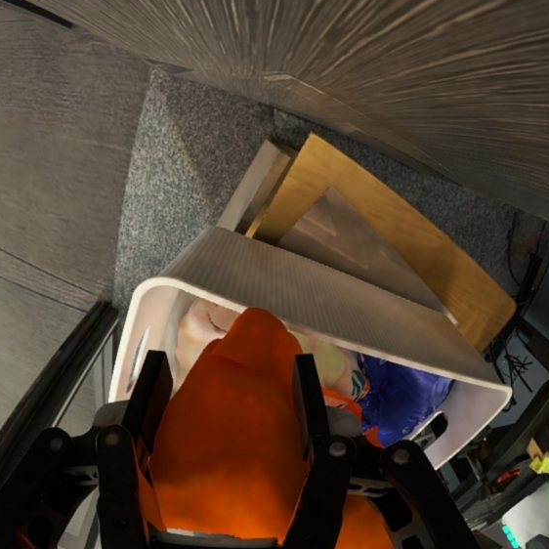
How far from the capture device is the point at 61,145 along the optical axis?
85.8 cm

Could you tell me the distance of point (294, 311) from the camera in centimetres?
23.5

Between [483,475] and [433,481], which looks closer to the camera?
[433,481]

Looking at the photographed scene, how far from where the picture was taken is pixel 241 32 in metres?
0.243

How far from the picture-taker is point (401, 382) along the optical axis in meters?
0.332

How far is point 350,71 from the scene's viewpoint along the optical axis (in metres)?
0.261

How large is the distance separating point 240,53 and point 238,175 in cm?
63.0

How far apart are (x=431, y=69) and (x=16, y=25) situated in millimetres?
1367

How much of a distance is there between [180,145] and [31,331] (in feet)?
3.769

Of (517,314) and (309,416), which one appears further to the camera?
(517,314)

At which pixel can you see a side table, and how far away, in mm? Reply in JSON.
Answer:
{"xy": [304, 178], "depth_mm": 323}

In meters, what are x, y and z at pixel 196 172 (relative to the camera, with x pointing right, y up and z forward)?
(-0.242, 0.318, 0.939)

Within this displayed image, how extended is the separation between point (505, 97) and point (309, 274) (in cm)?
22.9

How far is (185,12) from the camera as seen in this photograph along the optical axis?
213 millimetres

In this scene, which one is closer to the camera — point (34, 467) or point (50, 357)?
point (34, 467)

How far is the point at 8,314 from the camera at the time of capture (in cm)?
115.1

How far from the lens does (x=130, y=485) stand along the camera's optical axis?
0.220 ft

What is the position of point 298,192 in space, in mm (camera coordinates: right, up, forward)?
(26, 86, 330)
